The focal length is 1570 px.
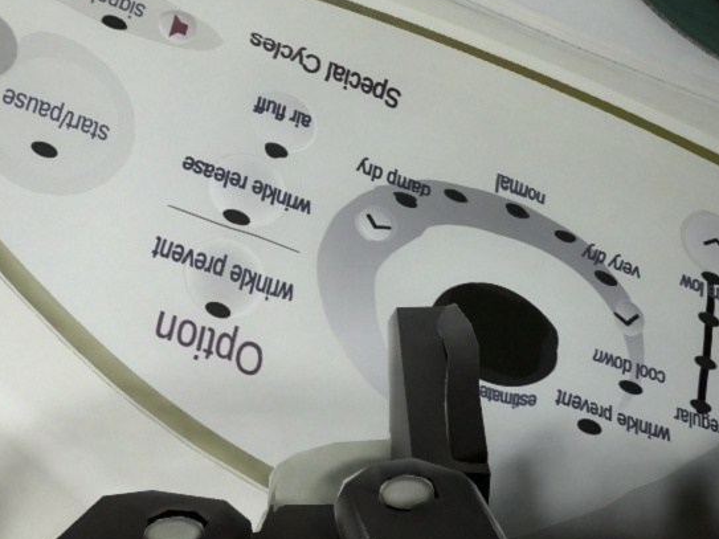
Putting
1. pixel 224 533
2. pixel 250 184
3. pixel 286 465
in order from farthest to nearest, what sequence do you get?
pixel 250 184
pixel 286 465
pixel 224 533

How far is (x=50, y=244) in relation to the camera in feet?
1.152

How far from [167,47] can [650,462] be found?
0.517ft

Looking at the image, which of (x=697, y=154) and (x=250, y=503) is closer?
(x=250, y=503)

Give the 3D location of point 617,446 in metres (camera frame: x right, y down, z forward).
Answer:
(0.064, 0.044, 0.392)

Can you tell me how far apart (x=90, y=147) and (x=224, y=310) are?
49 millimetres

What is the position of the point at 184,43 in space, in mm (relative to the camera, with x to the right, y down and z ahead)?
(-43, -55, 381)

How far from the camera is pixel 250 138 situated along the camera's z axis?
1.246ft

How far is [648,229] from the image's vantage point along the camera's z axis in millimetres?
419

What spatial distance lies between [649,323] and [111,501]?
0.302m

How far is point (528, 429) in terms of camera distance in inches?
15.10

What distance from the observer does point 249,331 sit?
0.363m

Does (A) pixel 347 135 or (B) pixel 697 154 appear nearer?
(A) pixel 347 135

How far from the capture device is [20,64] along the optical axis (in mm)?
361

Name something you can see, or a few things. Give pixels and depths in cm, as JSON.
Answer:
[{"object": "wrinkle release button", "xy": [239, 199], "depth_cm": 37.3}, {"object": "start button", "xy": [39, 101], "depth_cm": 36.0}, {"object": "wrinkle prevent button", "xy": [228, 292], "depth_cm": 36.4}, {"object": "temperature button", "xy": [717, 244], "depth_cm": 42.7}, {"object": "air fluff button", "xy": [268, 117], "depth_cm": 38.3}]

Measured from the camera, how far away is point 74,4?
0.372 meters

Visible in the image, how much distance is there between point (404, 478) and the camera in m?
0.123

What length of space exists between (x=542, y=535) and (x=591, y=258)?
0.248 feet
